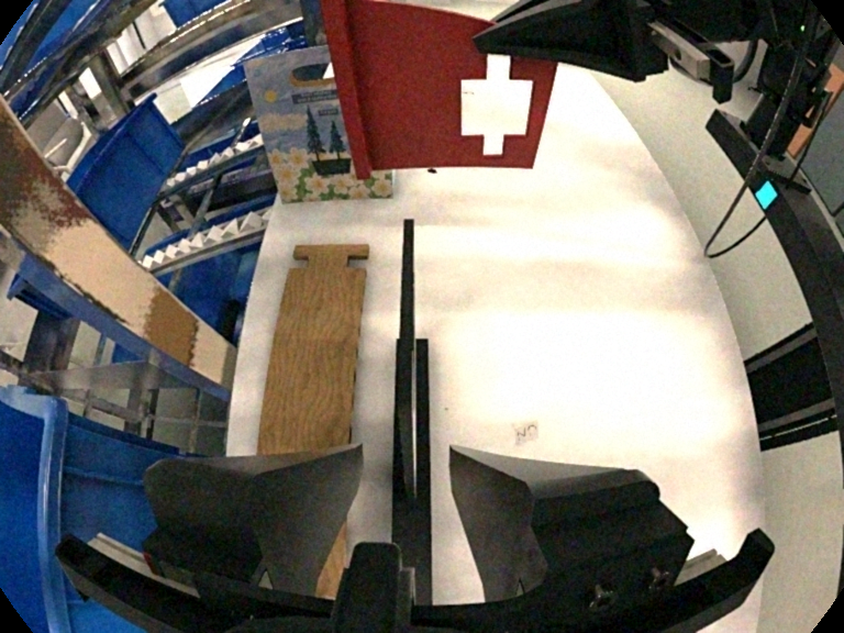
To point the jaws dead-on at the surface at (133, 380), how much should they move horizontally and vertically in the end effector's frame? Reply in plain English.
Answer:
Aligning the claw with the surface at (133, 380) in gripper coordinates takes 0.387 meters to the left and 0.053 meters down.
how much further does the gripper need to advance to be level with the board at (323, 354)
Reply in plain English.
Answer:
The approach depth from the fingertips to the board is about 0.125 meters.
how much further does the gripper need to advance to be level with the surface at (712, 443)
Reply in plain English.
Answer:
The approach depth from the fingertips to the surface at (712, 443) is about 0.088 meters.
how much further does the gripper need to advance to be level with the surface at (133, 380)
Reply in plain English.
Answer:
The approach depth from the fingertips to the surface at (133, 380) is about 0.218 meters.
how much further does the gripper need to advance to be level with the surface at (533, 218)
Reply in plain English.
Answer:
The approach depth from the fingertips to the surface at (533, 218) is about 0.207 meters.
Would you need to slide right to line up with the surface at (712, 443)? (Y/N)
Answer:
Y
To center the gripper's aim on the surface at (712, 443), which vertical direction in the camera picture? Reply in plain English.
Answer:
To be aimed dead at the surface at (712, 443), I should move in my camera view down.
